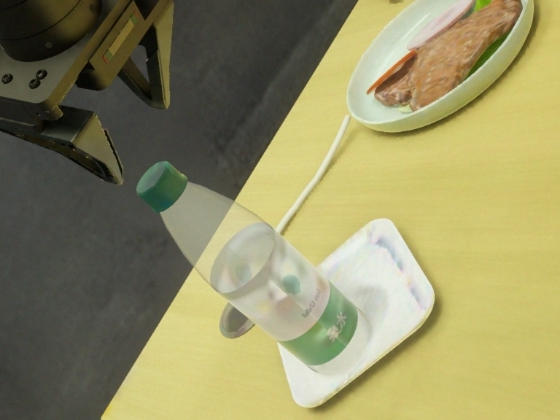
foreground pick, the spot at <559, 197> vs the tomato slice at <372, 89> - the spot at <559, 197>
foreground pick, the spot at <132, 17> vs the clear water bottle at <289, 288> - the spot at <132, 17>
foreground pick, the spot at <389, 28> vs the spot at <551, 177> - the spot at <551, 177>
the spot at <132, 382> camera range - 78.4 centimetres
the spot at <425, 70> camera range - 71.3 centimetres
the spot at <289, 203> depth value - 79.5 centimetres
point-to-point distance the spot at <389, 28>–the tomato slice at <372, 89> - 11.4 centimetres
